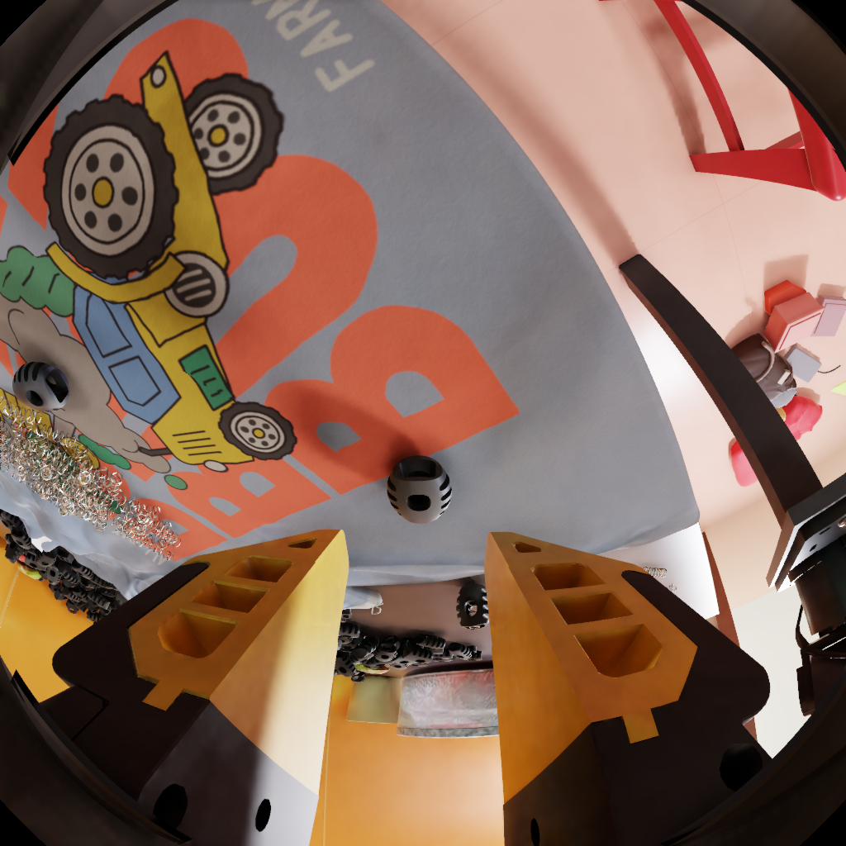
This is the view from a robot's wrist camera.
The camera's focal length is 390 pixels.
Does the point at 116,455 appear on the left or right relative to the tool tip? Left, no doubt.
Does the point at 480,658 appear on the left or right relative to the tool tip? Right, no doubt.
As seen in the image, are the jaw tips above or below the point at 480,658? The jaw tips appear above the point at 480,658 in the image.
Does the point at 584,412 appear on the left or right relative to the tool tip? Right, no doubt.
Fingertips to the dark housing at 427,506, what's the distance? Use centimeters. Around 1.2 centimeters, I'd say.
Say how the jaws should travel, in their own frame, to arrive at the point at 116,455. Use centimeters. It's 10.1 centimeters left, 1.3 centimeters up and 1.6 centimeters forward.
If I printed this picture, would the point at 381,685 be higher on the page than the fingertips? No.
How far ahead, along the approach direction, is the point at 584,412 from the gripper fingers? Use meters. 0.011 meters or so.
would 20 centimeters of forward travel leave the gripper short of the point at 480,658 no
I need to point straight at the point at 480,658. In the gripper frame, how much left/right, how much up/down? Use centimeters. Go 5.0 centimeters right and 24.2 centimeters down.
